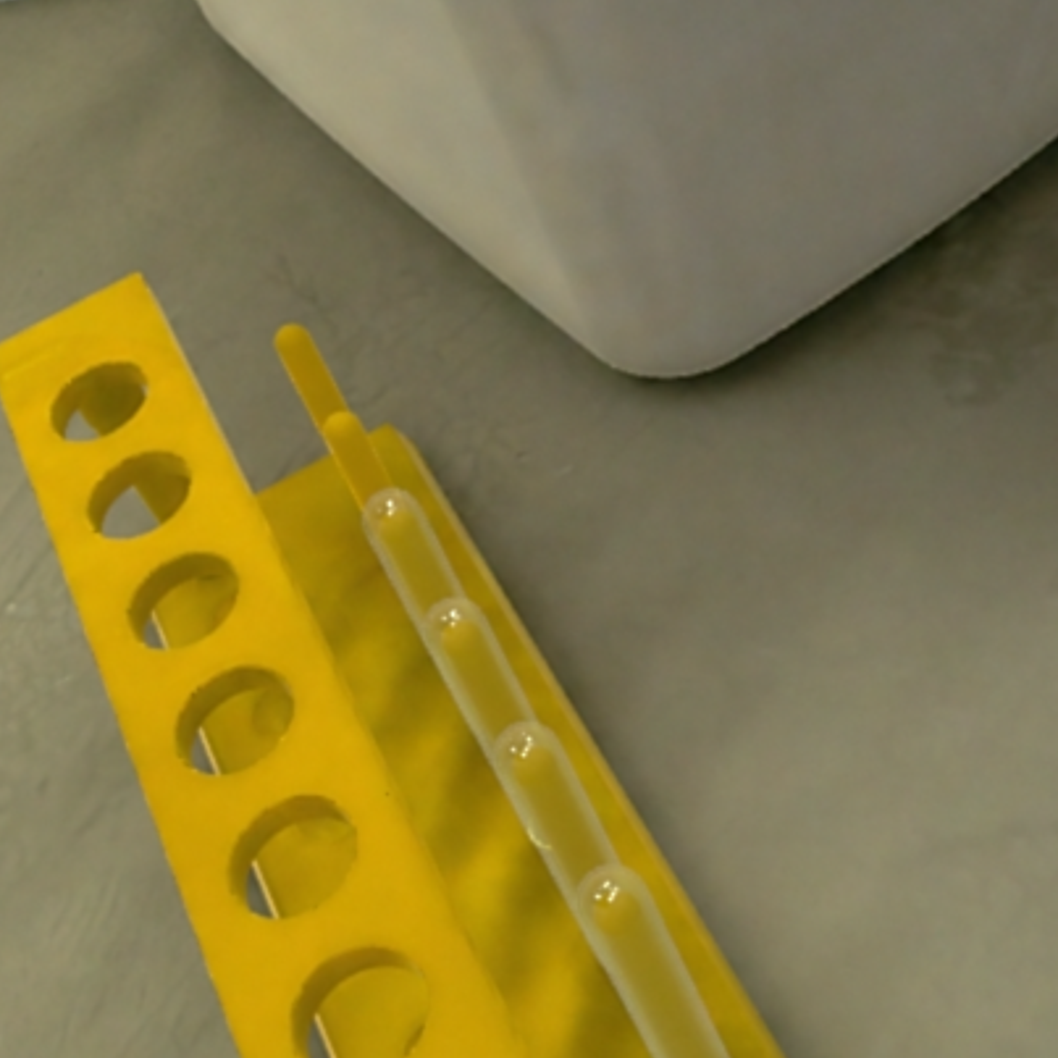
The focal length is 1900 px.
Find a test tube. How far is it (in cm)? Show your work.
Position in the image: (689, 1054)
Edges: (624, 1005), (687, 974)
Apparent size = √((687 - 624)² + (1005 - 974)²) = 70 px
Actual size ≈ 1.2 cm
Distance from the camera = focal length × actual size / apparent size = 1900 × 1.2 / 70 = 32.6 cm
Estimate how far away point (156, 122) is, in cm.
62.4
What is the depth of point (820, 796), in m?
0.39
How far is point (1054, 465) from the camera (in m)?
0.43
